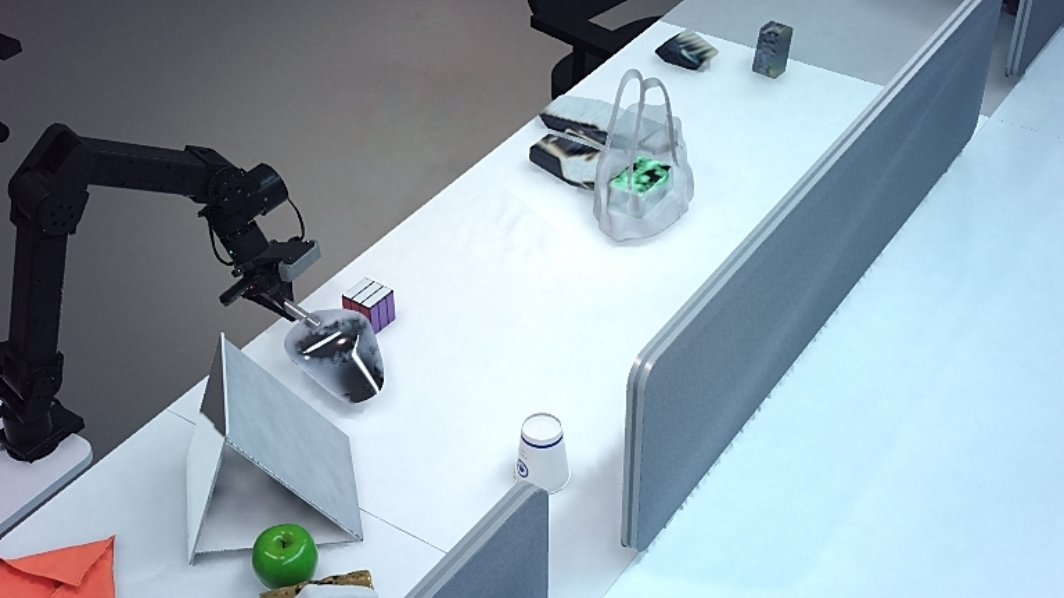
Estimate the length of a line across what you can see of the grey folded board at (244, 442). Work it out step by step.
Actual size: about 20.2 cm
Edges: (188, 450), (340, 430)
Apparent size = sqrt((340 - 188)^2 + (450 - 430)^2) = 153 px
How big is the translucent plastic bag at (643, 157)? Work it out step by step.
Actual size: about 24.9 cm
Edges: (643, 80), (643, 237)
Apparent size = 237 - 80 = 157 px
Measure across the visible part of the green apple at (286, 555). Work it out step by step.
Actual size: about 7.8 cm
Edges: (252, 562), (317, 549)
Apparent size = sqrt((317 - 252)^2 + (562 - 549)^2) = 66 px
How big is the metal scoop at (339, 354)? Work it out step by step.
Actual size: about 14.2 cm
Edges: (284, 343), (382, 363)
Apparent size = sqrt((382 - 284)^2 + (363 - 343)^2) = 100 px
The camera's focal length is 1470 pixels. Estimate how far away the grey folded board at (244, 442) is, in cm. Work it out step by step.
Depth = focal length * actual size / apparent size = 1470 * 20.2 / 153 = 194.1 cm
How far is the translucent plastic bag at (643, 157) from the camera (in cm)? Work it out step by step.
Depth = focal length * actual size / apparent size = 1470 * 24.9 / 157 = 233.1 cm
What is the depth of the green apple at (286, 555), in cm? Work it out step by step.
Depth = focal length * actual size / apparent size = 1470 * 7.8 / 66 = 173.7 cm
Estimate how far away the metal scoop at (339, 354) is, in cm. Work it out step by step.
Depth = focal length * actual size / apparent size = 1470 * 14.2 / 100 = 208.7 cm
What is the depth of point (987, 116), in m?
2.678
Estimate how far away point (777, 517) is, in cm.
190.5
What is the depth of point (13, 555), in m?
1.863
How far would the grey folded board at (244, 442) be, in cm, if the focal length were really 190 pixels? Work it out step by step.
Depth = focal length * actual size / apparent size = 190 * 20.2 / 153 = 25.1 cm
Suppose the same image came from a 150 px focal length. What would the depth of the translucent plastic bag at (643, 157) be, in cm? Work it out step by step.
Depth = focal length * actual size / apparent size = 150 * 24.9 / 157 = 23.8 cm
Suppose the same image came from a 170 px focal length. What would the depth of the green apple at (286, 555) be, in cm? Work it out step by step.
Depth = focal length * actual size / apparent size = 170 * 7.8 / 66 = 20.1 cm
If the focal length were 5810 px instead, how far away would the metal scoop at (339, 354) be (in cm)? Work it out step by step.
Depth = focal length * actual size / apparent size = 5810 * 14.2 / 100 = 825.0 cm
